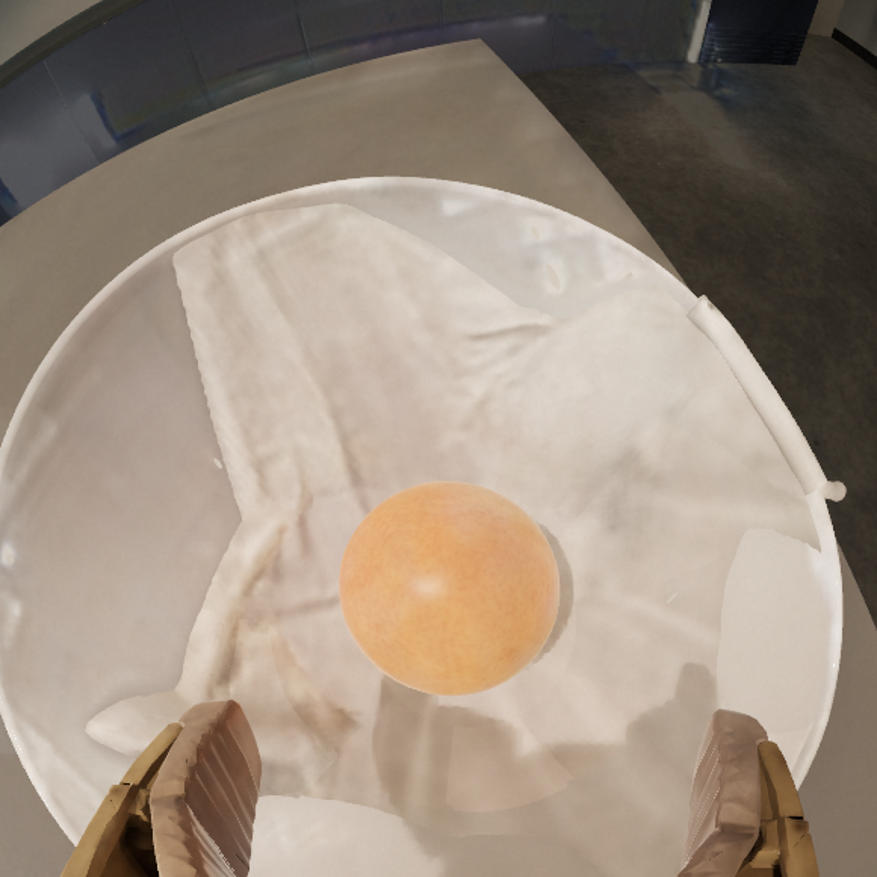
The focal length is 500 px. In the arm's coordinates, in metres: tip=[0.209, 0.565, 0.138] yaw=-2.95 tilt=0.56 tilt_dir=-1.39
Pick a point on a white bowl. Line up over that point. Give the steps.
White bowl: pixel (138, 569)
Where the gripper would land: (486, 689)
Error right in the image ≈ -0.134 m
Error up in the image ≈ 0.036 m
Image right, in the arm's axes = (cos(yaw), sin(yaw)) = (cos(-2.95), sin(-2.95)) = (-0.982, -0.190)
Image up, in the arm's axes = (-sin(yaw), cos(yaw)) = (0.190, -0.982)
Move = error right × image right + error up × image up = -0.134 × (-0.982, -0.190) + 0.036 × (0.190, -0.982) = (0.138, -0.010) m
Target = tip + move = (0.209, 0.565) + (0.138, -0.010) = (0.347, 0.555) m
Distance to move = √(0.138² + (-0.010)²) = 0.138 m
Lined up already (within 0.02 m)? 0.138 ≥ 0.02, so no
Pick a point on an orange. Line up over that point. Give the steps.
Orange: pixel (483, 599)
Where the gripper would land: (486, 689)
Error right in the image ≈ 0.003 m
Error up in the image ≈ 0.039 m
Image right, in the arm's axes = (cos(yaw), sin(yaw)) = (cos(-2.95), sin(-2.95)) = (-0.982, -0.190)
Image up, in the arm's axes = (-sin(yaw), cos(yaw)) = (0.190, -0.982)
Move = error right × image right + error up × image up = 0.003 × (-0.982, -0.190) + 0.039 × (0.190, -0.982) = (0.004, -0.039) m
Target = tip + move = (0.209, 0.565) + (0.004, -0.039) = (0.213, 0.526) m
Distance to move = √(0.004² + (-0.039)²) = 0.039 m
Lined up already (within 0.02 m)? 0.039 ≥ 0.02, so no
